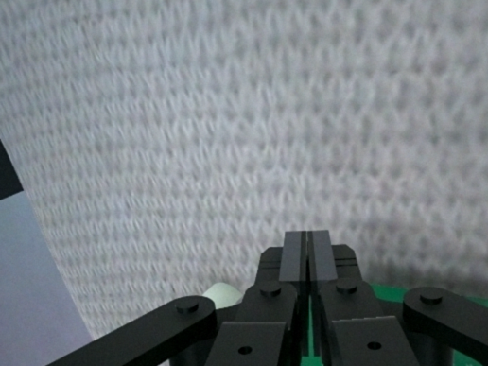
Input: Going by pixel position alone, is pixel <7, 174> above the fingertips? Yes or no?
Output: yes
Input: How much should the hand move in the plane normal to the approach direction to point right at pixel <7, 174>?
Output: 24.3 cm to the left, 4.1 cm down
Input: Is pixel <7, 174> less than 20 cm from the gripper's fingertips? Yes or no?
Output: no
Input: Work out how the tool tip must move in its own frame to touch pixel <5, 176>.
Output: 24.4 cm to the left, 4.2 cm down, 26.1 cm forward
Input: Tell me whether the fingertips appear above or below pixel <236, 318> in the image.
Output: above
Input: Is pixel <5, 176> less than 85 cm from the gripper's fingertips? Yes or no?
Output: yes
